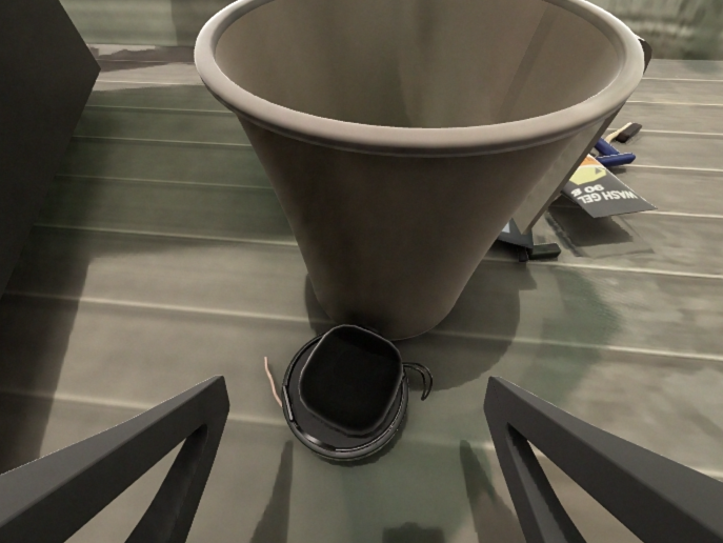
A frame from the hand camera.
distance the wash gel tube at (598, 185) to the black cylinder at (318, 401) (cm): 24.6
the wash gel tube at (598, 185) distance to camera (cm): 23.1
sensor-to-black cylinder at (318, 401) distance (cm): 13.6
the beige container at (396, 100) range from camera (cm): 18.4
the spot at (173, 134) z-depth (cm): 33.9
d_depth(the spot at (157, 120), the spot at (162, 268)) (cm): 12.7
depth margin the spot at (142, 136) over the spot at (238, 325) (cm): 13.6
